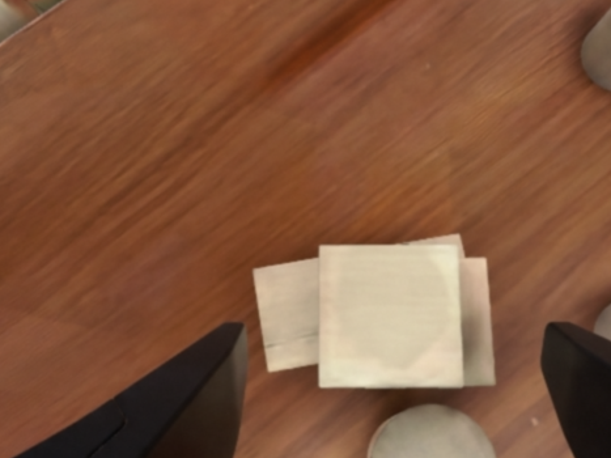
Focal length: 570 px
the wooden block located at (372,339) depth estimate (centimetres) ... 11.4
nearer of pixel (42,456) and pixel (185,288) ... pixel (42,456)
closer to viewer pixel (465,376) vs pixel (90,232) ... pixel (465,376)
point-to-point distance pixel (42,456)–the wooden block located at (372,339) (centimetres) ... 6.6
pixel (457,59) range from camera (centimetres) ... 21.5
